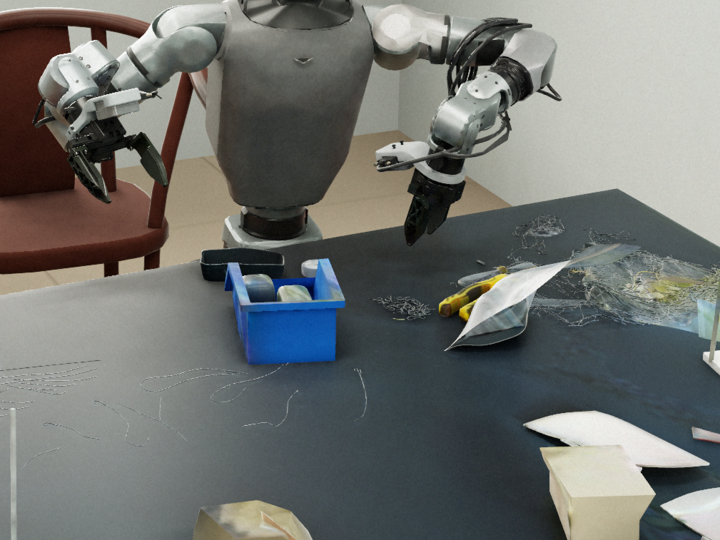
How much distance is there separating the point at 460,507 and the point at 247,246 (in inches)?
33.35

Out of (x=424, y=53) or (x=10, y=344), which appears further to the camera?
(x=424, y=53)

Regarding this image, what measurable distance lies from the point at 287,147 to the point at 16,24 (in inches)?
43.56

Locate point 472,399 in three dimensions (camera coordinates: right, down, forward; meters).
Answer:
(0.133, 0.152, 2.672)

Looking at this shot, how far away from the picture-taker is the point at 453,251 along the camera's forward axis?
3103mm

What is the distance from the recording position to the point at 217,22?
2.97m

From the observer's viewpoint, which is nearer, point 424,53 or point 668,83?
point 424,53

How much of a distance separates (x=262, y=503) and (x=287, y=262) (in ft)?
2.59

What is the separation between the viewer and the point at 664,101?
4744 mm

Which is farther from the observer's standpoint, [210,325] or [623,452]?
[210,325]

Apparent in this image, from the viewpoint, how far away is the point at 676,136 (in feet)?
15.49

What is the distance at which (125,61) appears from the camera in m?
2.98

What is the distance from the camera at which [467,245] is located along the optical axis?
3.13 meters

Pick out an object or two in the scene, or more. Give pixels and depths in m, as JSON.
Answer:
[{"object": "white face mask", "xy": [611, 431], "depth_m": 2.547}, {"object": "blue bin", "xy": [296, 320], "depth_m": 2.733}]

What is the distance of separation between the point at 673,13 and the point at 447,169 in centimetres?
184.4

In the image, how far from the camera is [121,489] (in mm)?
2443

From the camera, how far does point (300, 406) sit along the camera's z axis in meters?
2.64

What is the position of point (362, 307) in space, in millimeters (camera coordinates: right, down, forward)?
(4, 48, 2918)
